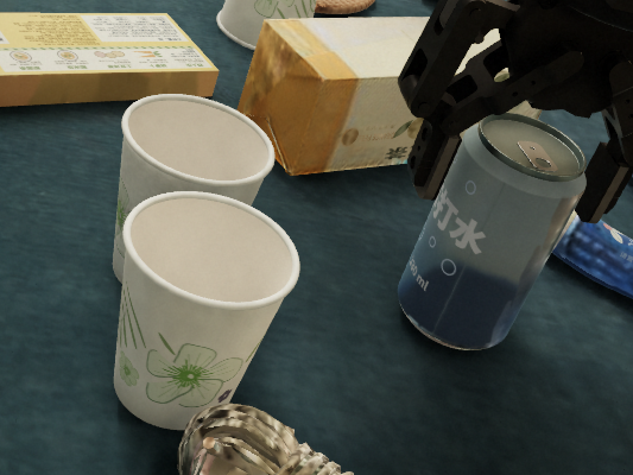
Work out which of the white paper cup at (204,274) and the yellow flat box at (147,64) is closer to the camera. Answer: the white paper cup
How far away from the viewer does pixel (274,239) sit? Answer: approx. 0.439 m
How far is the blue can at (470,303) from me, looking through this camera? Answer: approx. 0.516 m
